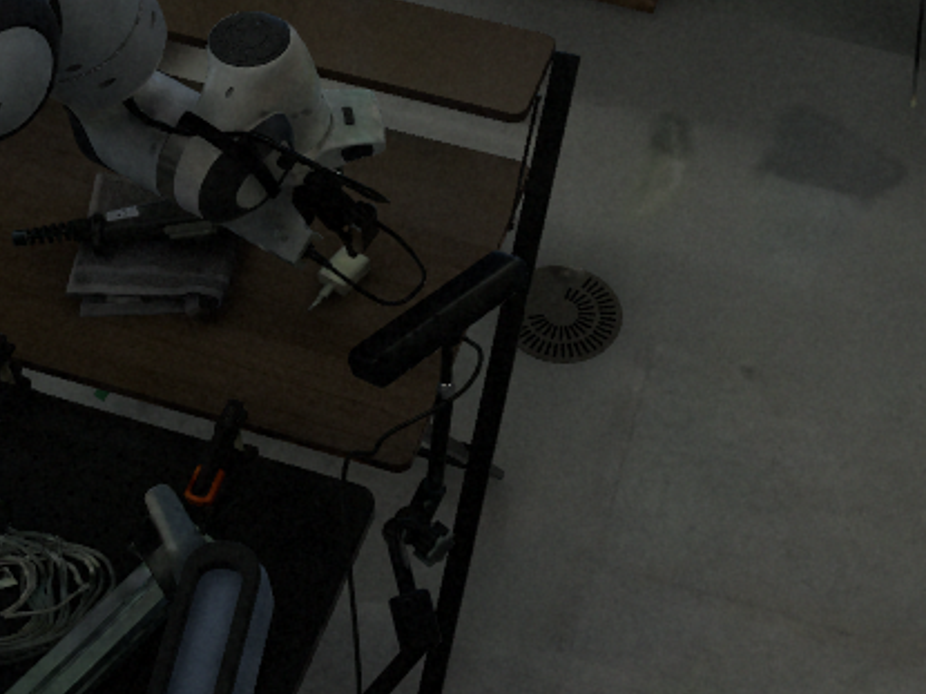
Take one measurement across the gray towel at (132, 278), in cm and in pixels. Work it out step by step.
Real span ≈ 17.2 cm
Edges: (69, 278), (229, 278)
Span in pixels = 229 − 69 = 160 px
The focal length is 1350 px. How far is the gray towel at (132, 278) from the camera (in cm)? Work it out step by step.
Depth = focal length × real span ÷ span in pixels = 1350 × 17.2 ÷ 160 = 145.1 cm
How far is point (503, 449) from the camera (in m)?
2.20
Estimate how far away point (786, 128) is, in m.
2.73
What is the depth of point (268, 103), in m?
1.15
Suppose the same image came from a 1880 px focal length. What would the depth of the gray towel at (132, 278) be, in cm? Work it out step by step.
Depth = focal length × real span ÷ span in pixels = 1880 × 17.2 ÷ 160 = 202.1 cm
